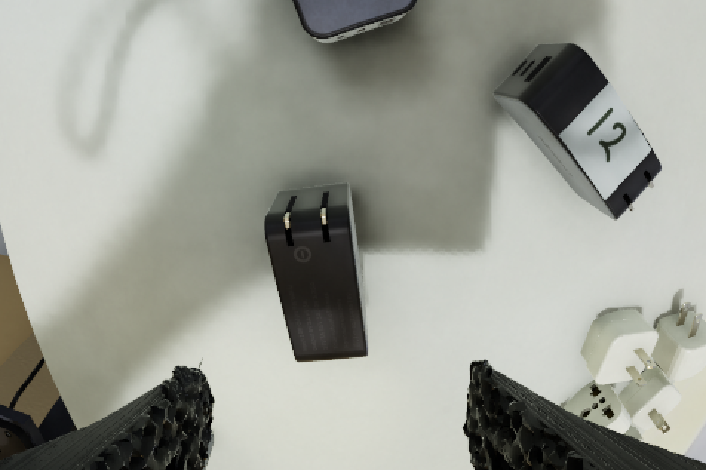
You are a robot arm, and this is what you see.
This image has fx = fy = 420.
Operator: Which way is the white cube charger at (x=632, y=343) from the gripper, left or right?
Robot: right
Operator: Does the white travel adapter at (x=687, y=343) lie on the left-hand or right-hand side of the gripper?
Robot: right
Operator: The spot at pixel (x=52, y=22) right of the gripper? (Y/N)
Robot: N
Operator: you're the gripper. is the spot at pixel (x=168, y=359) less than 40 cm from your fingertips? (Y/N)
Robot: Y
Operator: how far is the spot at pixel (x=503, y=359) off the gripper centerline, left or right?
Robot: right: 9.3 cm
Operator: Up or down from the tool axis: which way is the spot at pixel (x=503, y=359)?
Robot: down
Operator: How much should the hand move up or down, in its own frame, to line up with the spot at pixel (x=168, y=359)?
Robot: down: 8.1 cm
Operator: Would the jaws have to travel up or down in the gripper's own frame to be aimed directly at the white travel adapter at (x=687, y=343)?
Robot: down
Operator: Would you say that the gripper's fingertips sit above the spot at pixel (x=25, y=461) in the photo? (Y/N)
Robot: Y
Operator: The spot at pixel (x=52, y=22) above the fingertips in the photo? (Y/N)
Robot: Y
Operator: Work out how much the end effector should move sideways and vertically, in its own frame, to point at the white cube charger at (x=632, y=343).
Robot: right: 15.8 cm, down: 5.5 cm
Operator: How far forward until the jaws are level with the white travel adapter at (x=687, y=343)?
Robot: ~6.2 cm
